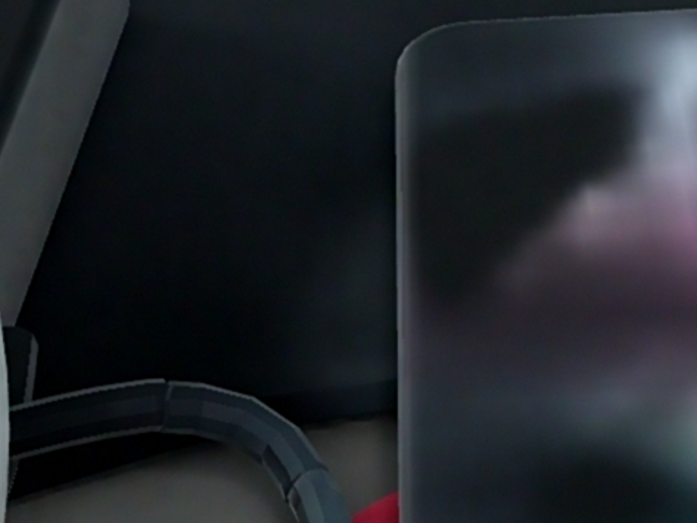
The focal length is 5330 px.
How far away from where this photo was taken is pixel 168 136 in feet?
1.635

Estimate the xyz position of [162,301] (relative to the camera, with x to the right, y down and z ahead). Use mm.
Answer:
(-16, 4, 473)

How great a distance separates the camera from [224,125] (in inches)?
19.67

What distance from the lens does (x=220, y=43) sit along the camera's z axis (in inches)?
20.23

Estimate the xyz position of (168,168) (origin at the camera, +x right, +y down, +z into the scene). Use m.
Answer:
(-0.017, -0.009, 0.493)

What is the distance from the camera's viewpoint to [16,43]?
471 millimetres

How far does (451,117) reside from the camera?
0.479 metres

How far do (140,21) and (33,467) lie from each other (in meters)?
0.079

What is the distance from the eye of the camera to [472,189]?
468mm

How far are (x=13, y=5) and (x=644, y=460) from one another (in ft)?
0.267

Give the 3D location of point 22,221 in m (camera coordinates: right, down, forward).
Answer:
(-0.029, -0.003, 0.468)

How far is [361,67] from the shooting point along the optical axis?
1.669 ft

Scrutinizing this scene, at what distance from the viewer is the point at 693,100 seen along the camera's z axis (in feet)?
1.576

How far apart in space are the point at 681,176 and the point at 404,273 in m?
0.028

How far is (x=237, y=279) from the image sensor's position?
0.475m

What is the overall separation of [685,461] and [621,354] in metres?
0.017
